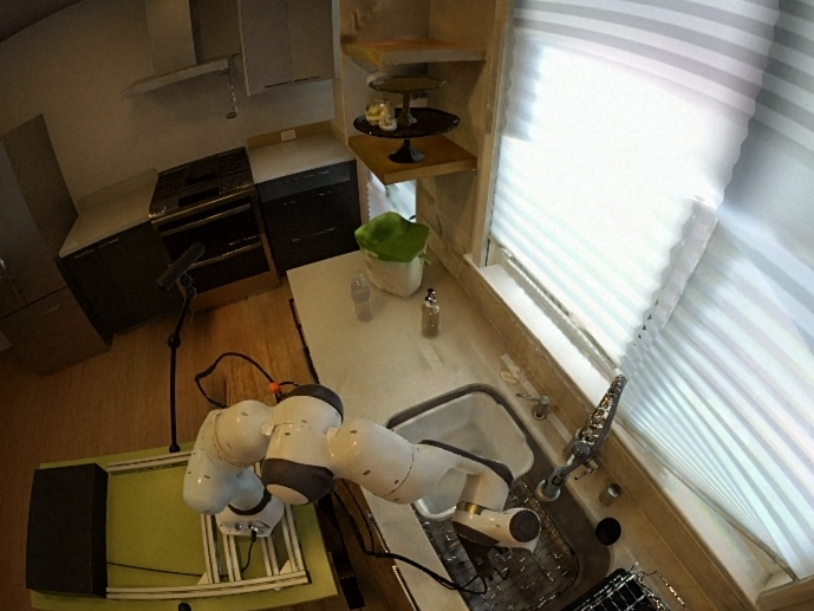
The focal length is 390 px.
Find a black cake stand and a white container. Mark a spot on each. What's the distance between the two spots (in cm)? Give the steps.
Black cake stand: at (435, 127), depth: about 102.9 cm
White container: at (397, 235), depth: about 135.4 cm
Difference in the image plane: about 30.1 cm
Depth difference = 135.4 - 102.9 = 32.5 cm
Straight-line distance = sqrt(difference in the image plane^2 + depth difference^2) = sqrt(30.1^2 + 32.5^2) = 44.3 cm
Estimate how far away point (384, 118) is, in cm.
96.5
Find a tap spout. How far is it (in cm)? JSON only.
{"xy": [553, 487], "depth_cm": 70.5}
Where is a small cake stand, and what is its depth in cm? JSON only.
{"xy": [425, 85], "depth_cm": 96.9}
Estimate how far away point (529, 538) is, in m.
0.648
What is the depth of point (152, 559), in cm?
75.0
